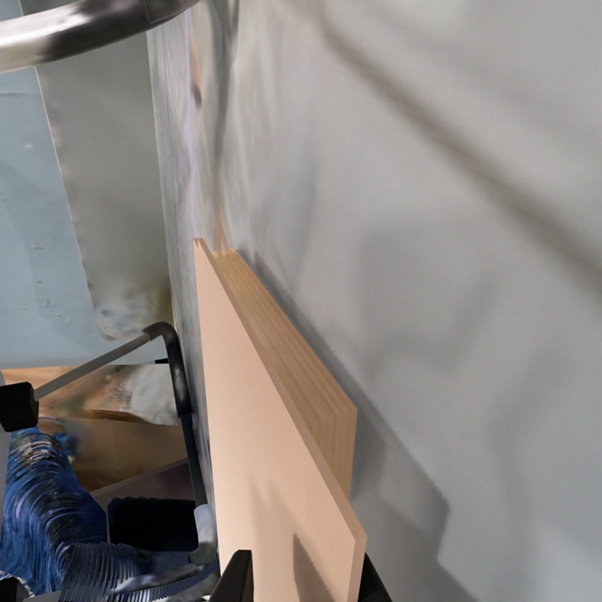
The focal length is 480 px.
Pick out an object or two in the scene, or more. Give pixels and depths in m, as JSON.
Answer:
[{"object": "cardboard sheet", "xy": [309, 542], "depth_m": 0.093}]

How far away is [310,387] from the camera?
12.9cm

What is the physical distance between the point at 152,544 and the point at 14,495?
0.199 metres

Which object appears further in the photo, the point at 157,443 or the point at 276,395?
the point at 157,443

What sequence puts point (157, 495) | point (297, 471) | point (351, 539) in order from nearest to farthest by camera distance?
1. point (351, 539)
2. point (297, 471)
3. point (157, 495)

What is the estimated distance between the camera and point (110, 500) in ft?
2.096

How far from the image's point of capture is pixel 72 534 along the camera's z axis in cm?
61.7

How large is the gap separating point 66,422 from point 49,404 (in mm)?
88

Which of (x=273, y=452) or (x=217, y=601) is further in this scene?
(x=273, y=452)

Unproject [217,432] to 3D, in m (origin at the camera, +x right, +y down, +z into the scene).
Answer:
(-0.036, 0.057, 0.207)

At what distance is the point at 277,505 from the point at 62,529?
63.2cm

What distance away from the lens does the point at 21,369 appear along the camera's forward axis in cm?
77.4

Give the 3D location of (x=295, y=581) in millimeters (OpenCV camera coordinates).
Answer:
(-1, 64, 108)

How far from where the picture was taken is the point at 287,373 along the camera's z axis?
13.6cm

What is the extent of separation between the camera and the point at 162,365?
80.3cm

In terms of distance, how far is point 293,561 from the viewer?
108 mm

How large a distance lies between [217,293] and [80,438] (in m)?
0.783

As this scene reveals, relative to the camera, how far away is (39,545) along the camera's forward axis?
2.047 ft
